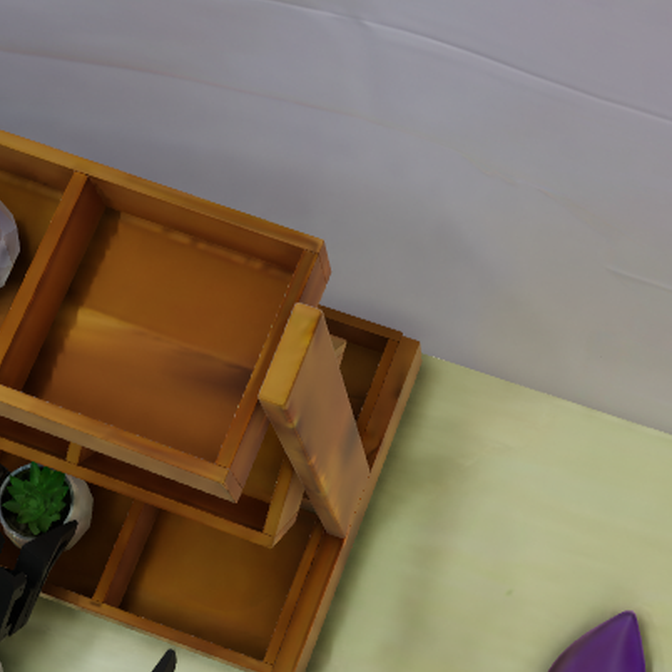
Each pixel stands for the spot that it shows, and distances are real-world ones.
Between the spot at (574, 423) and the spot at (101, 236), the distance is 0.44 m.
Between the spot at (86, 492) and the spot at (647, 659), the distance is 0.41 m.
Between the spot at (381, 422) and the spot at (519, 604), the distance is 0.16 m.
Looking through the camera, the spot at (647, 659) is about 1.07 m away.
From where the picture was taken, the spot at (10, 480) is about 1.08 m away.
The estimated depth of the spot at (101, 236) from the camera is 0.82 m.
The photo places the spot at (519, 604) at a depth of 1.09 m.
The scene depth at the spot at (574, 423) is 1.13 m.
